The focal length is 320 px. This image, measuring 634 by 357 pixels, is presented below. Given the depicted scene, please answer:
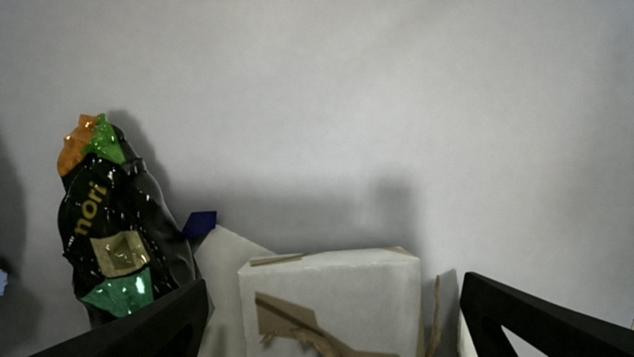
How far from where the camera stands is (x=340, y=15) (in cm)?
15.5

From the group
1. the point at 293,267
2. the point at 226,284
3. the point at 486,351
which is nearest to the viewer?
the point at 486,351

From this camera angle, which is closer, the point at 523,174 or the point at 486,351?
the point at 486,351

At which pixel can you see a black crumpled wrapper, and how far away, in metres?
[98,226], 0.113 metres

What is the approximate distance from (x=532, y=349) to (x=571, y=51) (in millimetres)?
142

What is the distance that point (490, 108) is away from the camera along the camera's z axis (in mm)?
153

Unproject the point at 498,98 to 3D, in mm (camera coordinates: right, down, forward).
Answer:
(86, -38, 153)

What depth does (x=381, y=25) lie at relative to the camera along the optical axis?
15.5 centimetres

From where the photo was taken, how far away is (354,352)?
0.12 meters

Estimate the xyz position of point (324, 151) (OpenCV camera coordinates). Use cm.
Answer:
(0.3, -1.3, 15.2)

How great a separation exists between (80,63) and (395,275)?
17.2 centimetres

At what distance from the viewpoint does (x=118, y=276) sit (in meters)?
0.11

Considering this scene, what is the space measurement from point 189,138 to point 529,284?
0.17 m

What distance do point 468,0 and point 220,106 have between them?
0.426ft

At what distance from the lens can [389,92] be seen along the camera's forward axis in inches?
6.04

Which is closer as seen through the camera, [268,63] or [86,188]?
[86,188]

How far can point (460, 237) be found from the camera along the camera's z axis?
150 millimetres

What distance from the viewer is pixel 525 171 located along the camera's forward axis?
151 millimetres
